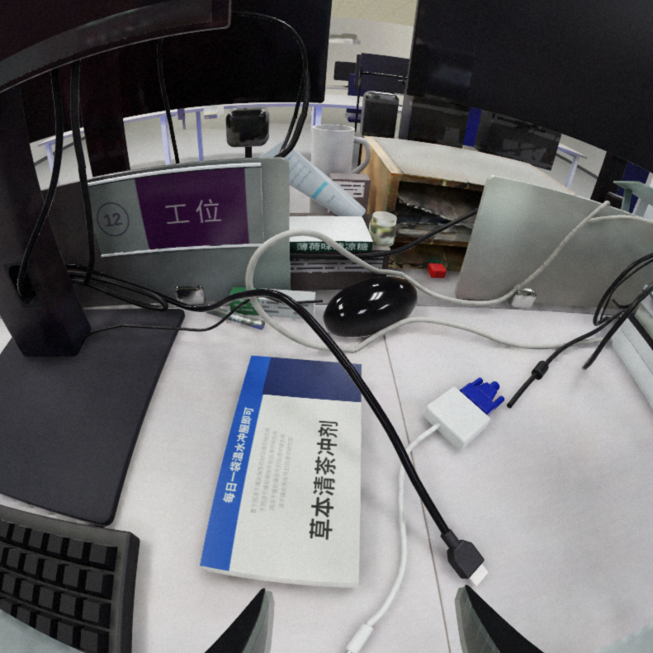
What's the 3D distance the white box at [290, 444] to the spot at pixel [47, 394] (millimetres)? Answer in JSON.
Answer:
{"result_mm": 258}
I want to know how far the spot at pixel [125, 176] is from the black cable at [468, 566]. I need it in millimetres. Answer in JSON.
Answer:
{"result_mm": 431}
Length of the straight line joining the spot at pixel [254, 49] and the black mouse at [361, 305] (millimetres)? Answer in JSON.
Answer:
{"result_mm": 405}
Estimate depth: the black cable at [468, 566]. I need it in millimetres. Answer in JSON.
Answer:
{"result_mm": 182}
